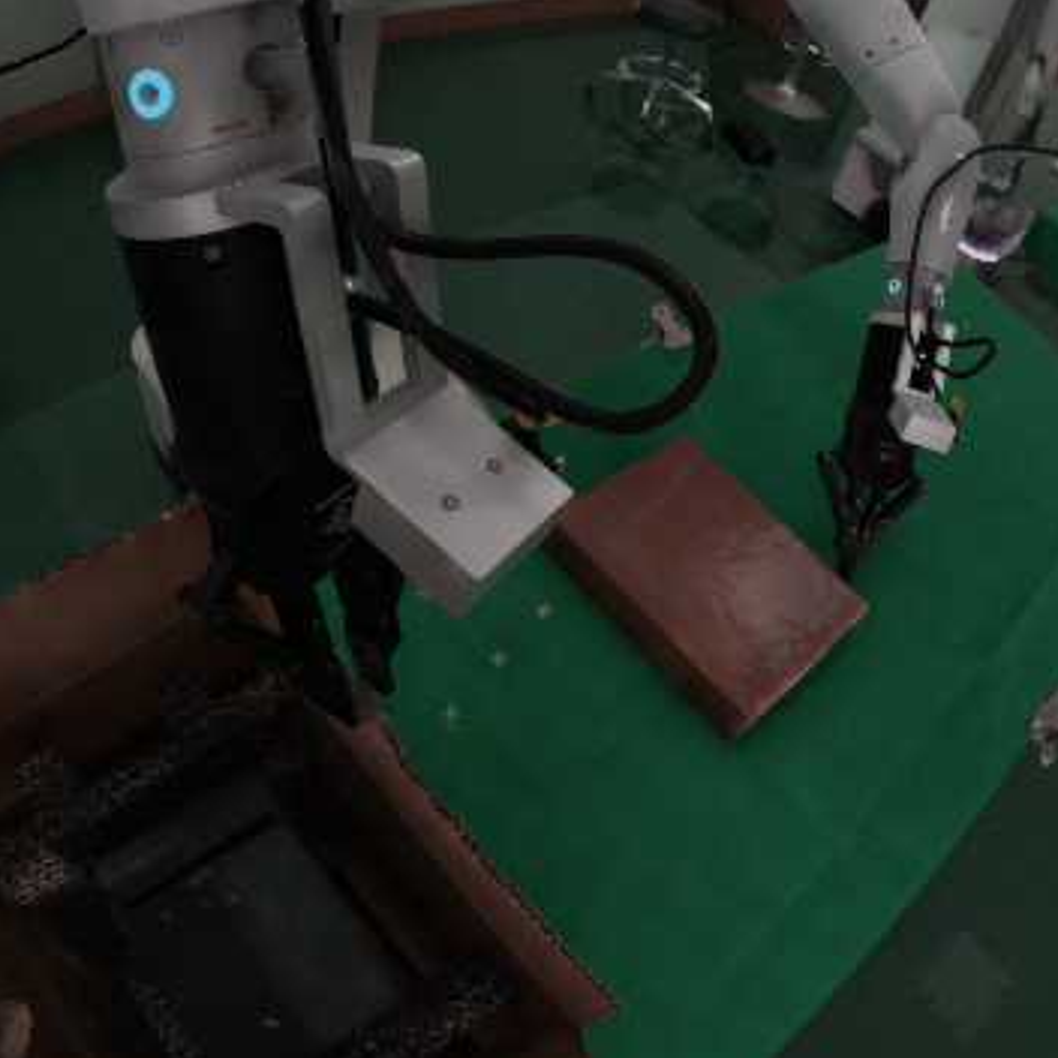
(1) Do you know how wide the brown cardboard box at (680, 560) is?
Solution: around 0.240m
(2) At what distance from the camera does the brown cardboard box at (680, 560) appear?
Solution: around 0.715m
